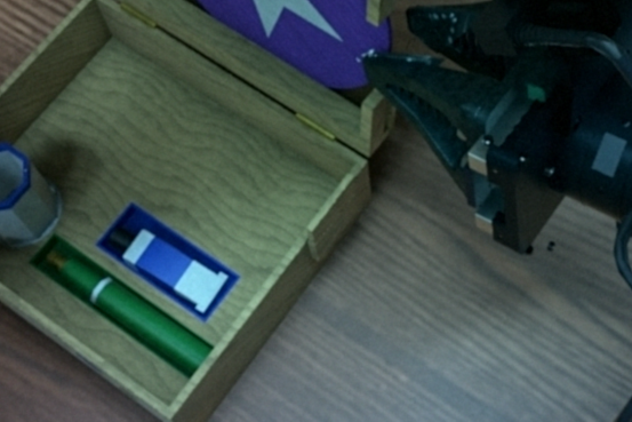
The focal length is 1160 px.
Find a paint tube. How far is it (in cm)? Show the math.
Position in the image: (174, 275)
Opposite edges: (114, 229), (215, 295)
Size in pixels = sqrt((215 - 114)^2 + (295 - 229)^2) = 121 px
Physical size ≈ 6.4 cm
Depth = focal length * physical size / size in pixels = 1160 * 6.4 / 121 = 61.4 cm
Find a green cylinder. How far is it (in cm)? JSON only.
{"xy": [149, 326], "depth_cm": 57.5}
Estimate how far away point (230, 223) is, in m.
0.606
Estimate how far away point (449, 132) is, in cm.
50.6
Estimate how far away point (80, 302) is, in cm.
58.7
